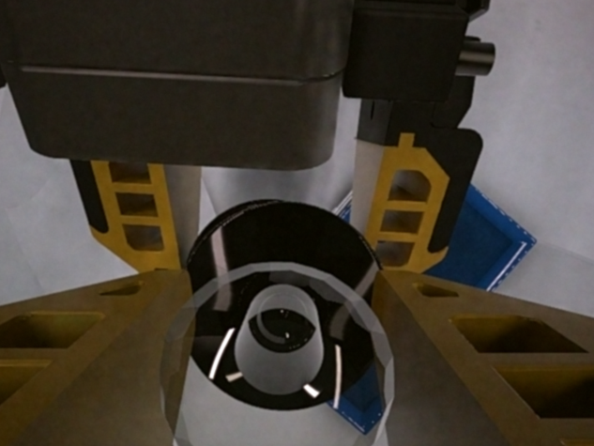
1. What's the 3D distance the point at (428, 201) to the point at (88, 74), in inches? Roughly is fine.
roughly 4 in
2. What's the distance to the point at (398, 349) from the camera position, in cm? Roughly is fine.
roughly 6 cm
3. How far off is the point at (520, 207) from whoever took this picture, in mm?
roughly 240 mm
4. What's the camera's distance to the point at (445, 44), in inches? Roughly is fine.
roughly 2 in
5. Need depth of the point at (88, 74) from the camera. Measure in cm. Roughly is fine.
roughly 5 cm
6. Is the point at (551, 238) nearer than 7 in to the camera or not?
no
